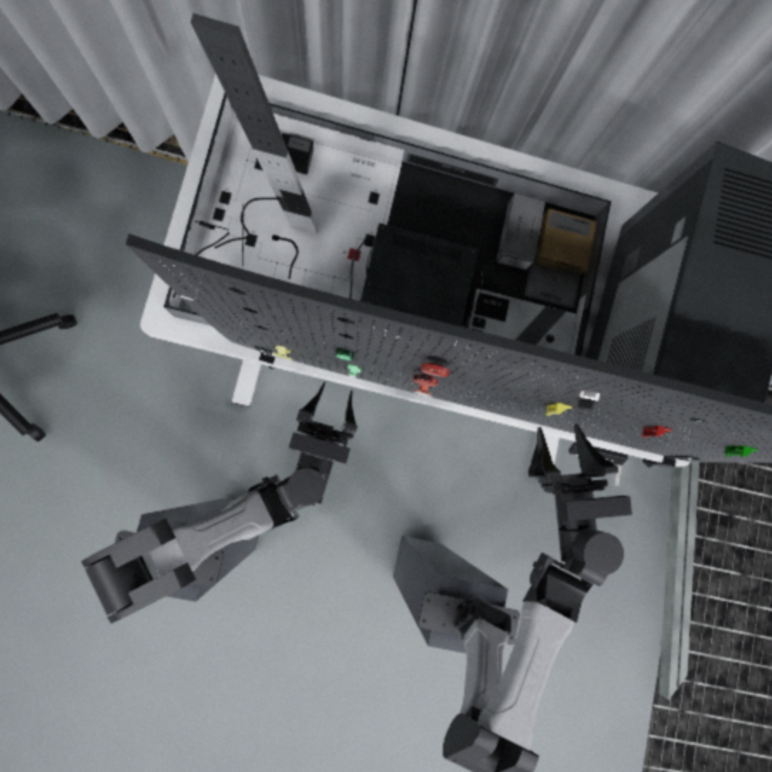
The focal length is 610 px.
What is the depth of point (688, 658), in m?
2.15
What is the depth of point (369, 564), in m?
2.04
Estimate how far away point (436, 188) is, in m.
1.32
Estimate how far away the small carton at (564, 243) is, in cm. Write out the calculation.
True size ≈ 11.7 cm
Edges: (558, 269), (572, 215)
Apparent size = √((572 − 558)² + (269 − 215)²) = 56 px
Depth = focal length × true size / apparent size = 610 × 11.7 / 56 = 127.4 cm
